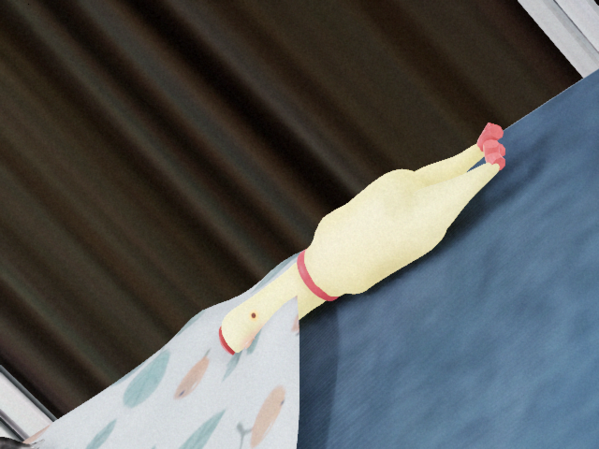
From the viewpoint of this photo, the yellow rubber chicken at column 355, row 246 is 24.8 in away.
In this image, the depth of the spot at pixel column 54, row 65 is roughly 37.5 in.
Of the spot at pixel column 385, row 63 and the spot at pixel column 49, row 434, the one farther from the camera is the spot at pixel column 385, row 63.
